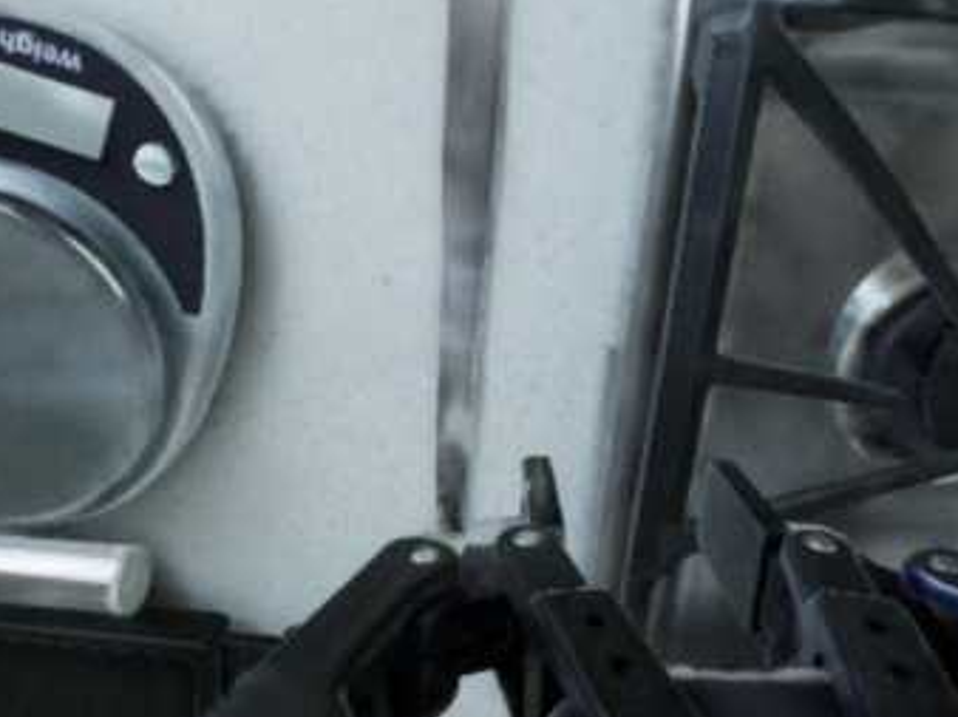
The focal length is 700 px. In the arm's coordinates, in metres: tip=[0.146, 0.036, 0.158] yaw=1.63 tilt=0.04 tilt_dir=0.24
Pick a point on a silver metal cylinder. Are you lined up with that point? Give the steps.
Silver metal cylinder: pixel (12, 565)
Spot straight below the gripper: (564, 350)
Offset right in the picture ≈ -0.227 m
Offset up in the picture ≈ -0.090 m
Picture right, in the arm's axes = (cos(yaw), sin(yaw)) = (cos(1.63), sin(1.63)) = (-0.059, 0.998)
Picture up, in the arm's axes = (-sin(yaw), cos(yaw)) = (-0.998, -0.059)
Move = offset right × picture right + offset up × picture up = -0.227 × (-0.059, 0.998) + (-0.090) × (-0.998, -0.059) = (0.103, -0.221) m
Goal = tip + move = (0.146, 0.036) + (0.103, -0.221) = (0.249, -0.185) m
Distance to move = √(0.103² + (-0.221)²) = 0.244 m
Lined up (within 0.02 m)? 0.244 ≥ 0.02, so no
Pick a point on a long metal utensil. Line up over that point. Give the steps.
Long metal utensil: pixel (469, 233)
Spot straight below the gripper: (564, 350)
Offset right in the picture ≈ -0.040 m
Offset up in the picture ≈ 0.047 m
Picture right, in the arm's axes = (cos(yaw), sin(yaw)) = (cos(1.63), sin(1.63)) = (-0.059, 0.998)
Picture up, in the arm's axes = (-sin(yaw), cos(yaw)) = (-0.998, -0.059)
Move = offset right × picture right + offset up × picture up = -0.040 × (-0.059, 0.998) + 0.047 × (-0.998, -0.059) = (-0.045, -0.043) m
Goal = tip + move = (0.146, 0.036) + (-0.045, -0.043) = (0.101, -0.007) m
Distance to move = √((-0.045)² + (-0.043)²) = 0.062 m
Lined up before moving (within 0.02 m)? 0.062 ≥ 0.02, so no
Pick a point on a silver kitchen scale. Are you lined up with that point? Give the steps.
Silver kitchen scale: pixel (49, 267)
Spot straight below the gripper: (564, 350)
Offset right in the picture ≈ -0.186 m
Offset up in the picture ≈ 0.036 m
Picture right, in the arm's axes = (cos(yaw), sin(yaw)) = (cos(1.63), sin(1.63)) = (-0.059, 0.998)
Picture up, in the arm's axes = (-sin(yaw), cos(yaw)) = (-0.998, -0.059)
Move = offset right × picture right + offset up × picture up = -0.186 × (-0.059, 0.998) + 0.036 × (-0.998, -0.059) = (-0.025, -0.188) m
Goal = tip + move = (0.146, 0.036) + (-0.025, -0.188) = (0.121, -0.152) m
Distance to move = √((-0.025)² + (-0.188)²) = 0.190 m
Lined up (within 0.02 m)? 0.190 ≥ 0.02, so no
